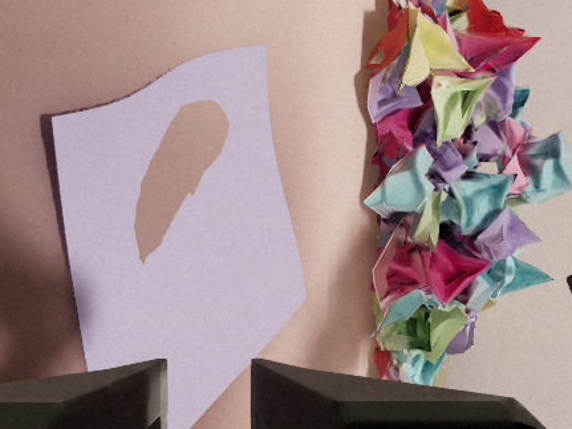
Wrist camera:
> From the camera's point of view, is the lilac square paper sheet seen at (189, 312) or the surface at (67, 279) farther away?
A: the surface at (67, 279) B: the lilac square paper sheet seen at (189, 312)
B
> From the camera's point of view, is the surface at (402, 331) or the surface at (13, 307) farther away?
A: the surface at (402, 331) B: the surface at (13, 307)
A
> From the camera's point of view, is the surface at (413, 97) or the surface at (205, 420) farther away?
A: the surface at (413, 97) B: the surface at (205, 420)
A
